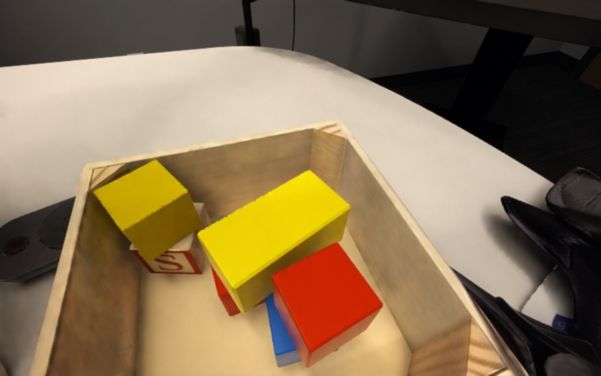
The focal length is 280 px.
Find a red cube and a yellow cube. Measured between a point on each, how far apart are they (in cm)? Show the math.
Red cube: pixel (343, 300), depth ≈ 9.0 cm
Yellow cube: pixel (138, 207), depth ≈ 11.4 cm
Gap across the image ≈ 8.6 cm
Depth gap = 11.4 − 9.0 = 2.4 cm
Distance = √(gap across the image² + depth gap²) = √(8.6² + 2.4²) = 8.9 cm
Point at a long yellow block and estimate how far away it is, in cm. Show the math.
Pixel: (250, 234)
Edge pixels: (217, 275), (340, 197)
Span in pixels = √((340 − 217)² + (275 − 197)²) = 146 px
Actual span ≈ 5.7 cm
Distance = focal length × actual span / span in pixels = 280 × 5.7 / 146 = 10.9 cm
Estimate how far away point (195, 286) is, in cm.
14.9
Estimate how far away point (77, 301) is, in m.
0.094
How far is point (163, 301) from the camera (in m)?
0.143
